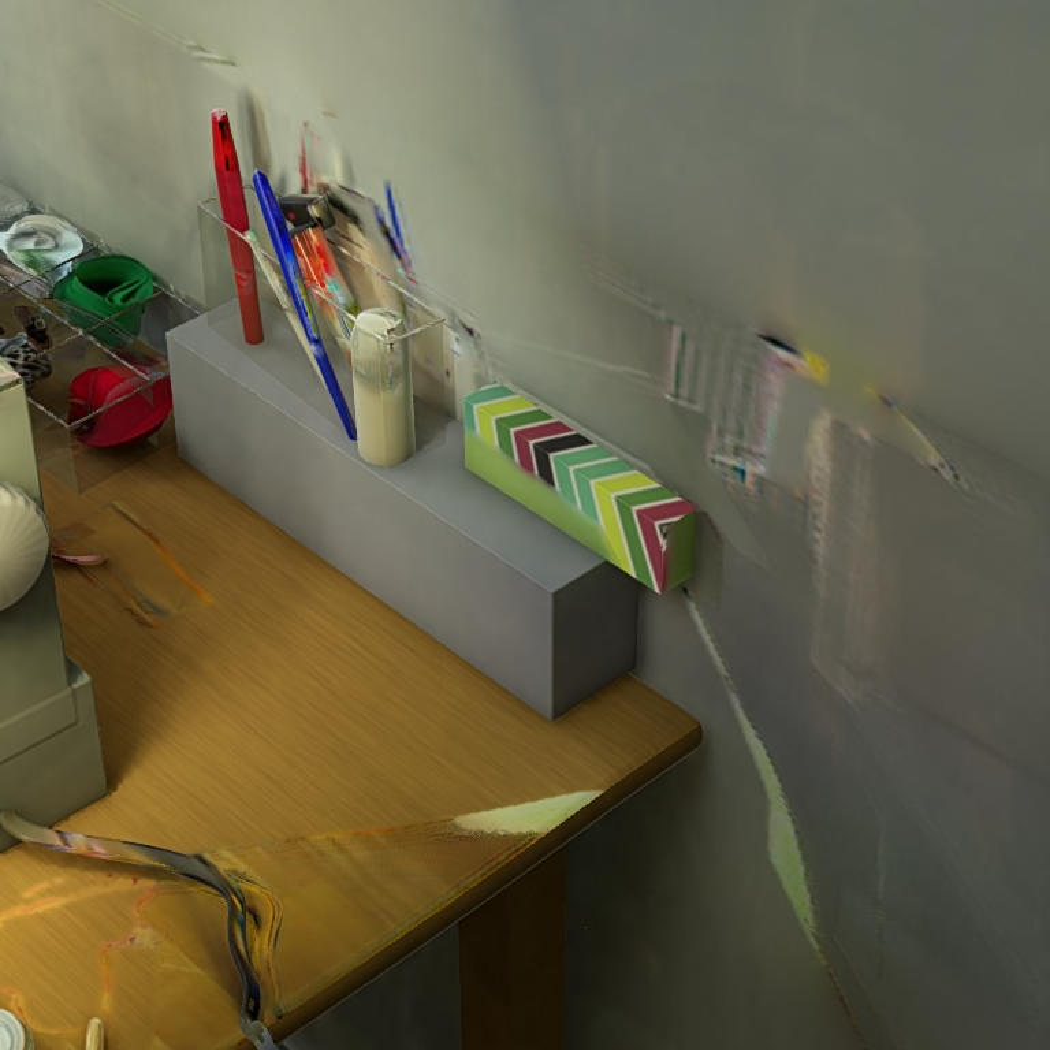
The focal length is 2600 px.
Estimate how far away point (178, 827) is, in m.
1.430
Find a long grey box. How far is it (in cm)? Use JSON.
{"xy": [569, 606], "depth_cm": 145.2}
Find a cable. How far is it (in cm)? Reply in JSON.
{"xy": [153, 859], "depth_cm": 138.2}
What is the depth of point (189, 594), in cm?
158.7
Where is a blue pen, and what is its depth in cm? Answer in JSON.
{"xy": [271, 205], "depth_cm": 150.1}
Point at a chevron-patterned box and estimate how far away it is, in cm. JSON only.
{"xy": [626, 517], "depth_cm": 142.4}
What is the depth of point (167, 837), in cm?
142.4
